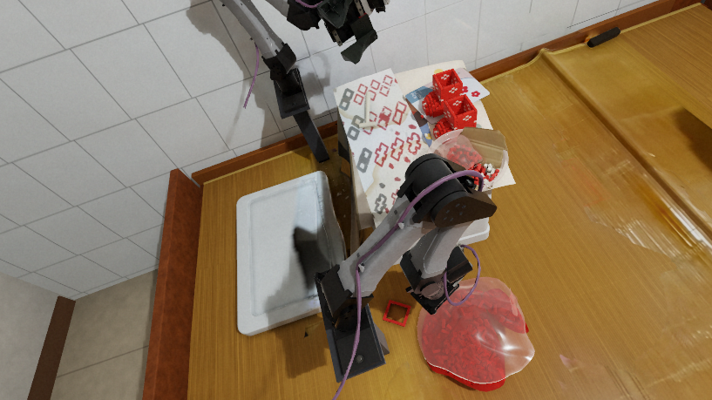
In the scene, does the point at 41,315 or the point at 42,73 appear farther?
the point at 41,315

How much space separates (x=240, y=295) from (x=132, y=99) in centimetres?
75.8

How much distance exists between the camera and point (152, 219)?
1.677 meters

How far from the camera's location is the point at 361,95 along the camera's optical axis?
3.628 feet

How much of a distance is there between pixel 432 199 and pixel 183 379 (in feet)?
3.339

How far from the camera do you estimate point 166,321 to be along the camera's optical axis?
42.92 inches

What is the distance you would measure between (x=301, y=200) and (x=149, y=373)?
68.4 centimetres

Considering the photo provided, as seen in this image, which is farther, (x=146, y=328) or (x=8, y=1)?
(x=146, y=328)

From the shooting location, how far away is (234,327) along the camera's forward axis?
1.144 meters

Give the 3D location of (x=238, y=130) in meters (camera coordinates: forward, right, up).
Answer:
(1.424, -0.458, 0.278)

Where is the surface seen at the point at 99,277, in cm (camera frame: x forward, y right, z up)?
(189.6, -129.3, -39.8)

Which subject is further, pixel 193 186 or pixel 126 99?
pixel 193 186

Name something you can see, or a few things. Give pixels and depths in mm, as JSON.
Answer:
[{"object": "red brick container", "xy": [450, 80], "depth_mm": 955}, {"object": "white rectangular container", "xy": [281, 276], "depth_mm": 1177}]

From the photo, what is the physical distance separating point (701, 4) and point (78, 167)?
2.728m

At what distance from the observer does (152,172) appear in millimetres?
1485

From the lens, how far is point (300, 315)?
3.514 feet

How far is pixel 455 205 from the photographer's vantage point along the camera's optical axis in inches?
17.55

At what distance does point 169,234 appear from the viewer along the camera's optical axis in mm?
1255
